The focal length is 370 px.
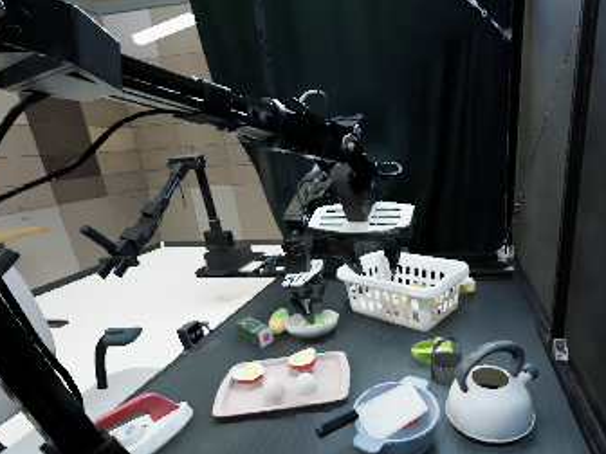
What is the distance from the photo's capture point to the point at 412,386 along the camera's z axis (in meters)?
0.50

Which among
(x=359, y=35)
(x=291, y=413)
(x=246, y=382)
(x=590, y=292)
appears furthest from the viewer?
(x=359, y=35)

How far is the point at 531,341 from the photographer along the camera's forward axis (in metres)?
0.64

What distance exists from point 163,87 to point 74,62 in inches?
2.93

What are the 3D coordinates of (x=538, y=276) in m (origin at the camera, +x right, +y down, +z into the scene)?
(0.553, 0.116, 0.761)

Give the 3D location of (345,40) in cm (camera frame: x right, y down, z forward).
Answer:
(15.7, -54.7, 119.6)

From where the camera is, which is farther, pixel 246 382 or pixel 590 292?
pixel 246 382

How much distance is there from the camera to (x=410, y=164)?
124.5 cm

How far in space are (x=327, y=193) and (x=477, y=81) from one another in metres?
0.62

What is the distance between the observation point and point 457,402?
1.518 feet

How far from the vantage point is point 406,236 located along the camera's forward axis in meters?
0.49

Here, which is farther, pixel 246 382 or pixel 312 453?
pixel 246 382

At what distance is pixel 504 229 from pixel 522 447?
2.770ft

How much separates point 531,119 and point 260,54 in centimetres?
85.7

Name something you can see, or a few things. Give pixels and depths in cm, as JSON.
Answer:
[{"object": "pink rectangular board", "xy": [237, 395], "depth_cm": 65.2}, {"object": "blue pan", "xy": [410, 447], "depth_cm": 41.0}, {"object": "white kettle", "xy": [480, 395], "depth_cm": 44.1}, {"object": "white basket", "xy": [459, 276], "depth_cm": 75.1}]

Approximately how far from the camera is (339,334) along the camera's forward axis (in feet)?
2.64

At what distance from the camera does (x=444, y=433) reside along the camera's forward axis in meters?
0.47

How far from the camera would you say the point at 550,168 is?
0.68 m
